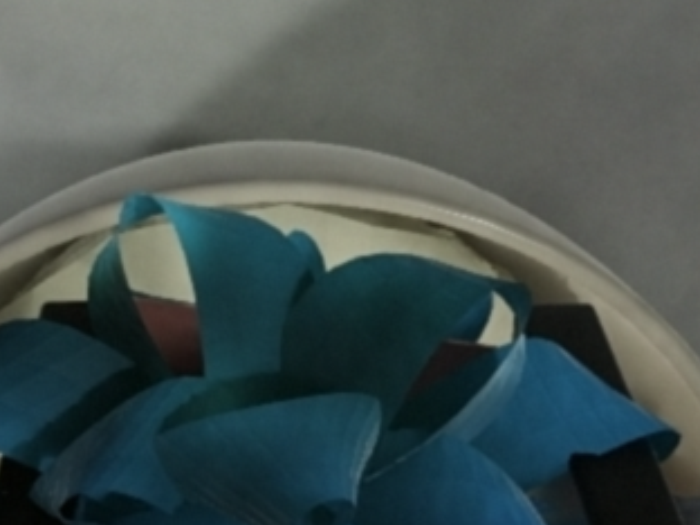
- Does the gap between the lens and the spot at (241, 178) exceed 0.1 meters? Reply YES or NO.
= YES.
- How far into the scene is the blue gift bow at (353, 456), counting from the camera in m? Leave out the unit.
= 0.088
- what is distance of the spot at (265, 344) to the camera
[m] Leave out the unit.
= 0.099
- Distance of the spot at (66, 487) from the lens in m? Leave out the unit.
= 0.084
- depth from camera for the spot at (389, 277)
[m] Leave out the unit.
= 0.096
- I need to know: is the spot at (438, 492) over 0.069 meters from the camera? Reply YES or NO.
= YES.
